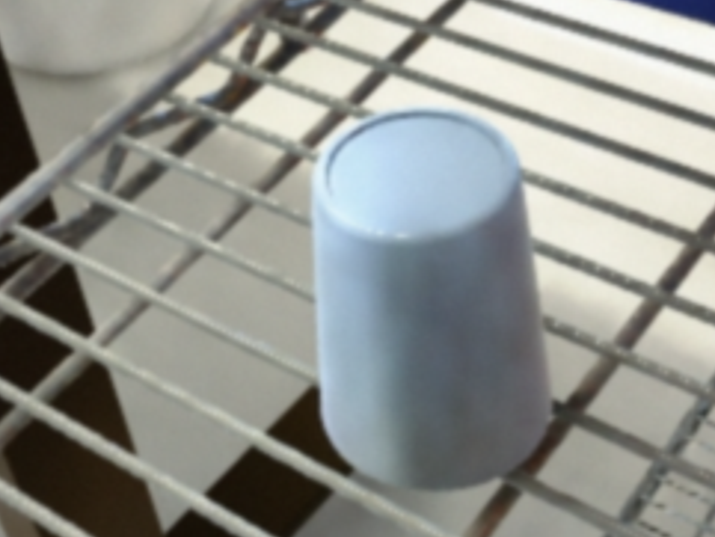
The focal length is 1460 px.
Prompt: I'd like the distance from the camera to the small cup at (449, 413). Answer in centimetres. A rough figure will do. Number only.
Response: 28

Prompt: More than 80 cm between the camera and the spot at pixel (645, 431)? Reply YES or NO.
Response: YES

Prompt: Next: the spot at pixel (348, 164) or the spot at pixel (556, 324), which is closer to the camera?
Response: spot at pixel (348, 164)

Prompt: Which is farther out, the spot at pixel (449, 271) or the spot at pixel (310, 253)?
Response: spot at pixel (310, 253)

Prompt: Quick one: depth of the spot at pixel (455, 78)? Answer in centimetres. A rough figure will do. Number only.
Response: 153

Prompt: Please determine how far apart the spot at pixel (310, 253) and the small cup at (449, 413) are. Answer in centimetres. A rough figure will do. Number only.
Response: 109

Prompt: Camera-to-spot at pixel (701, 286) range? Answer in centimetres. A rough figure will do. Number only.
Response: 130

